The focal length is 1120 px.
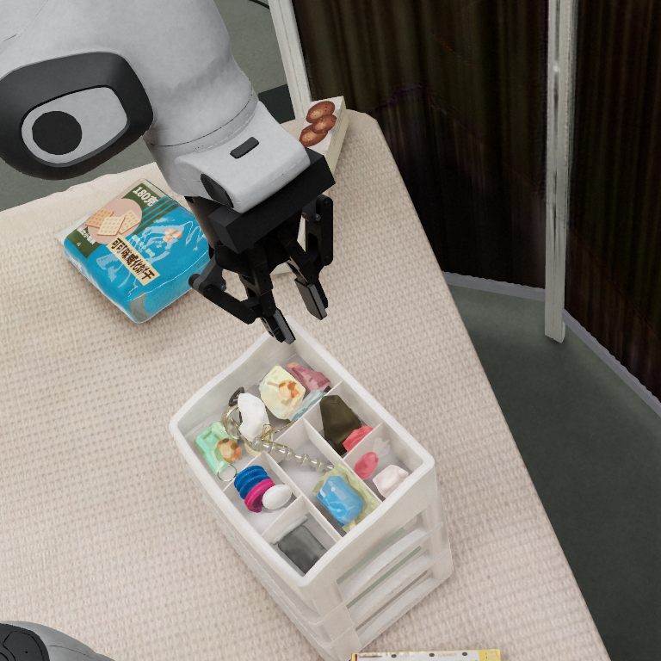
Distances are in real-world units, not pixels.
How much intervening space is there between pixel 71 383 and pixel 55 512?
0.168 meters

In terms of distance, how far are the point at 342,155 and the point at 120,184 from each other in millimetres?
302

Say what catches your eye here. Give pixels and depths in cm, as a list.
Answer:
- pale yellow packet (284, 398): 102.0 cm
- blue snack bag (145, 223): 139.2 cm
- green packet (208, 443): 102.8 cm

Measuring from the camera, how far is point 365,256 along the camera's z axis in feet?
4.522

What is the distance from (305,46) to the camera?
1745 millimetres

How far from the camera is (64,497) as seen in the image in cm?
124.7

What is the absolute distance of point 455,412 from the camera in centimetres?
123.4

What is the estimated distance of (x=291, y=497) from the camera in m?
0.994

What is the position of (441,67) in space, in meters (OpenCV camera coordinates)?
(0.163, -0.388, 1.654)

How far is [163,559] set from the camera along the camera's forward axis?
1.186 metres

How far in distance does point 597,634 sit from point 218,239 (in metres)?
0.546

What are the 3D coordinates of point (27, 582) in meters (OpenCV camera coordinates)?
(-0.323, 0.269, 1.196)

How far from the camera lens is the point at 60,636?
727 millimetres

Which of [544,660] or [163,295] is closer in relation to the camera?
[544,660]

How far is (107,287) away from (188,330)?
0.110 metres

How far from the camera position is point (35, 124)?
0.735 meters

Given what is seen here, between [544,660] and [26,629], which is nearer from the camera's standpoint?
[26,629]

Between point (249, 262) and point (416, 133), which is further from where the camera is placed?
point (416, 133)
